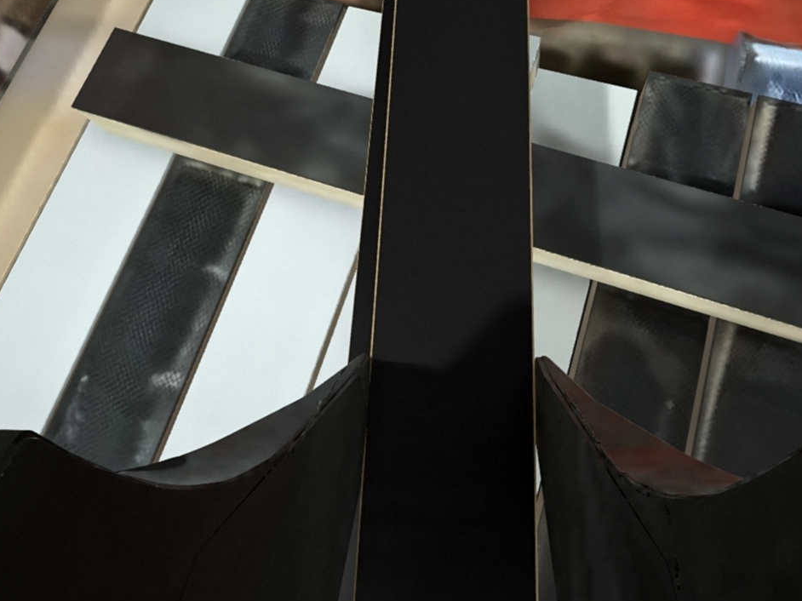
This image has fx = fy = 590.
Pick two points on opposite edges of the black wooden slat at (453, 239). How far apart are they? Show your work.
Physical size ≈ 3.9 cm
Opposite edges: (379, 239), (532, 239)
Apparent size = 532 − 379 = 153 px
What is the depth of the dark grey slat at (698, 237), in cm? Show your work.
Physical size ≈ 4.3 cm
Opposite edges: (679, 305), (711, 192)
Apparent size = √((711 − 679)² + (305 − 192)²) = 117 px
Distance = focal length × physical size / apparent size = 590 × 4.3 / 117 = 21.7 cm
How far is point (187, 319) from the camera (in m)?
0.23
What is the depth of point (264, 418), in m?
0.10
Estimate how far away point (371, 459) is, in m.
0.13
